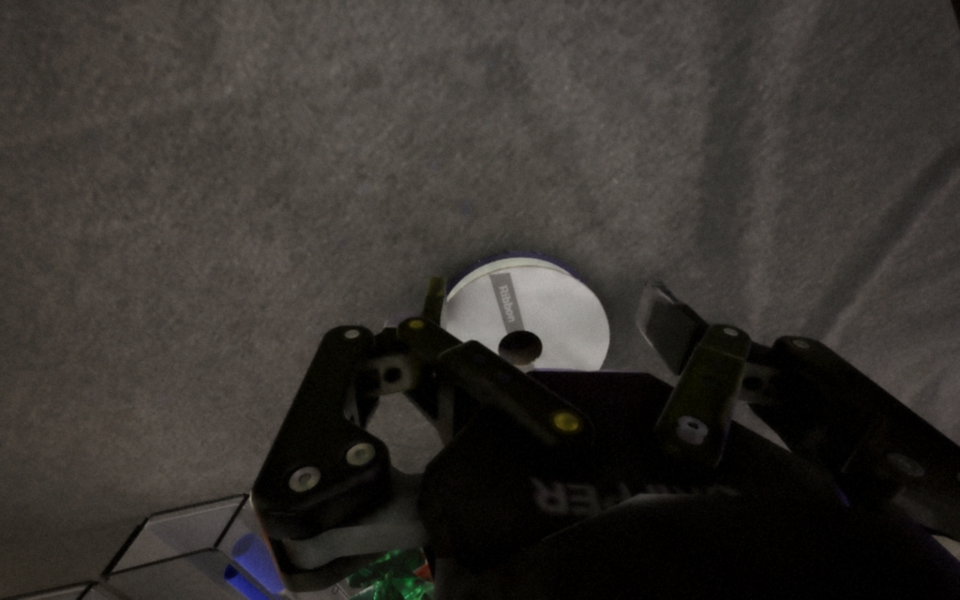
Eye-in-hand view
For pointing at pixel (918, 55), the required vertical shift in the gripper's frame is up.
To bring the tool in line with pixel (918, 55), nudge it right.
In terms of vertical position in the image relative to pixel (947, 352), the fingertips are further up.
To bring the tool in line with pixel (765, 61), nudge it right.
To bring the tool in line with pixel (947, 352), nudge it right.
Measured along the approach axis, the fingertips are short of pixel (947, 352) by 1 cm.
